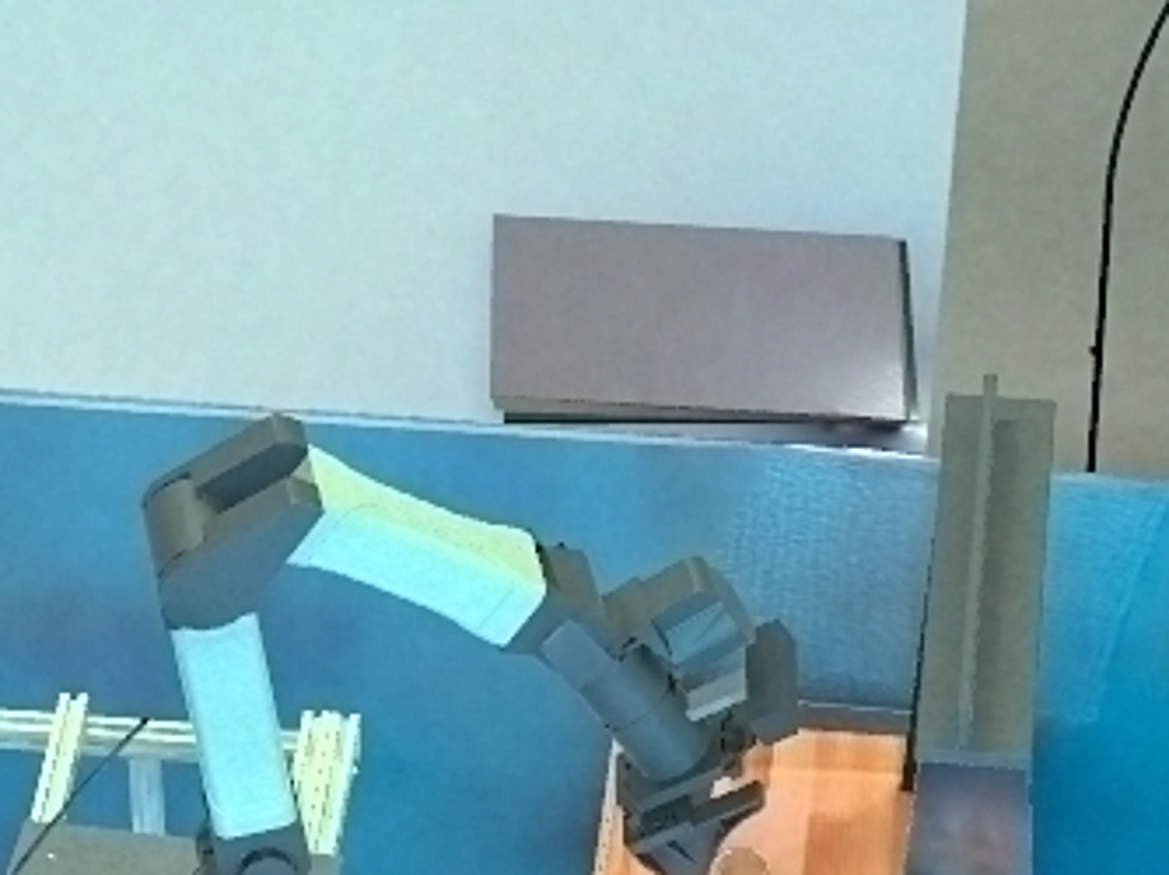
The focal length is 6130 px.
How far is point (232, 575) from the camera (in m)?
3.89
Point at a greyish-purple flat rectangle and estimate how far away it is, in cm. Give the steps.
Position in the image: (722, 302)
Endpoints: (490, 318), (913, 322)
Span in the image = sqrt((913 - 490)^2 + (322 - 318)^2) = 423 px
Actual span: about 31.0 cm
Depth = focal length * actual span / span in the image = 6130 * 31.0 / 423 = 449.2 cm
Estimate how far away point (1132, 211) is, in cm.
573.4
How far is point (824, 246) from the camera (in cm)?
455.7
